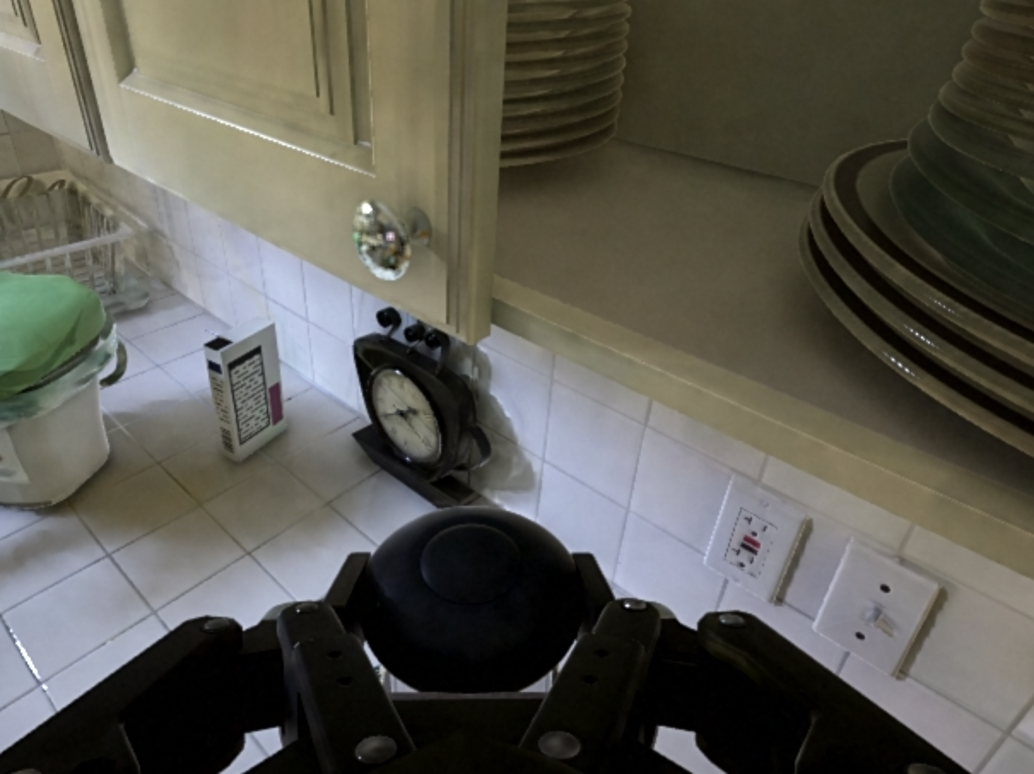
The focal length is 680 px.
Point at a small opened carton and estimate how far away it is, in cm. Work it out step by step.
Position in the image: (248, 369)
Opposite edges: (212, 395), (281, 383)
Apparent size = sqrt((281 - 212)**2 + (395 - 383)**2) = 70 px
Real size ~ 9.6 cm
Depth = focal length * real size / apparent size = 680 * 9.6 / 70 = 93.3 cm
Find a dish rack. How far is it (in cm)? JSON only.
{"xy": [84, 228], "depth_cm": 141.6}
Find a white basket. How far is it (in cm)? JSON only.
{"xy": [29, 441], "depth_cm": 76.8}
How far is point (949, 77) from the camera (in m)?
0.397
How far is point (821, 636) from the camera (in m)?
0.609
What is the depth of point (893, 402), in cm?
24.9
